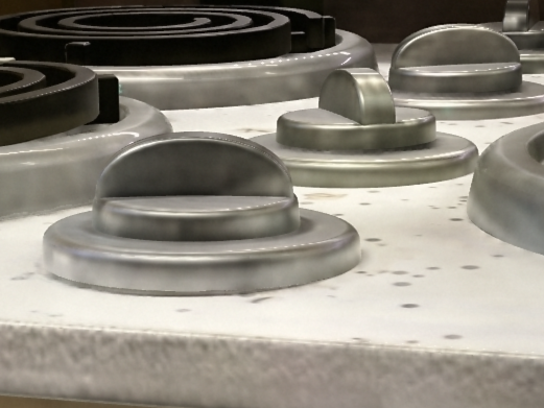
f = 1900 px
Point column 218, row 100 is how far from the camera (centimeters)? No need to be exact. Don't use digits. Fifty-one centimetres
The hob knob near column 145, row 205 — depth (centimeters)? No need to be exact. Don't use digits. Thirty-one centimetres
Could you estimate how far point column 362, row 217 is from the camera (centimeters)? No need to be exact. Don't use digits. Thirty-six centimetres
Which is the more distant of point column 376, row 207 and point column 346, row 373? Point column 376, row 207
